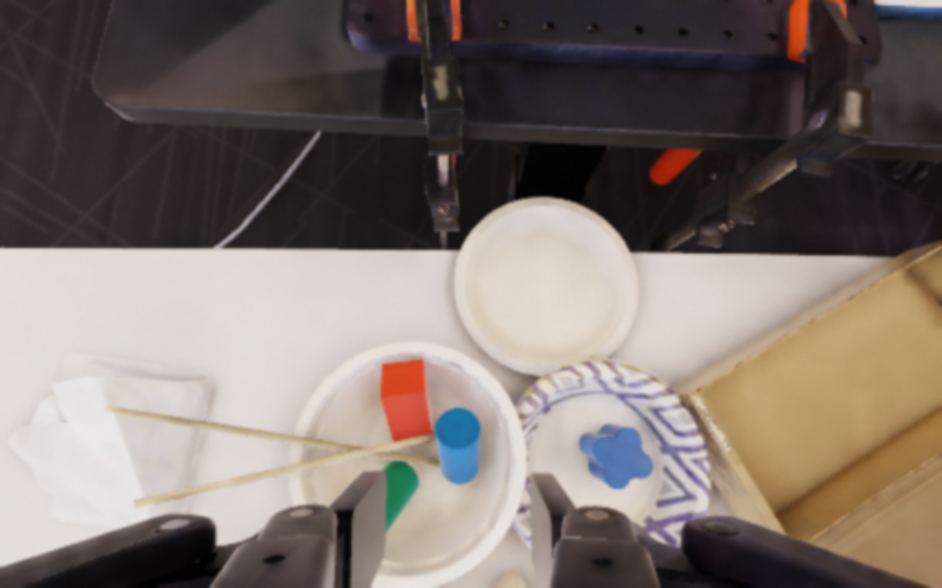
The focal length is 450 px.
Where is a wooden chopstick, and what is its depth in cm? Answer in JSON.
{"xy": [409, 441], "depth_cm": 31.7}
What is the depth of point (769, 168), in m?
0.265
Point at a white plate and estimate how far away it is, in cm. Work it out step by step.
Pixel: (523, 293)
Edges: (458, 308), (632, 258)
Size in the image = sqrt((632 - 458)^2 + (308 - 258)^2) = 181 px
Real size: about 15.0 cm
Distance from the camera = focal length * real size / size in the image = 450 * 15.0 / 181 = 37.3 cm
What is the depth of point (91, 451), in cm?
33.8
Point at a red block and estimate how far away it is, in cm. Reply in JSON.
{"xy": [403, 405], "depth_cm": 30.0}
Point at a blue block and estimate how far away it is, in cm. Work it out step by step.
Pixel: (451, 432)
Edges: (437, 446), (480, 446)
Size in the image = 480 - 437 = 43 px
Real size: about 2.7 cm
Distance from the camera = focal length * real size / size in the image = 450 * 2.7 / 43 = 28.3 cm
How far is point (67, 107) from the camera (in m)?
1.232
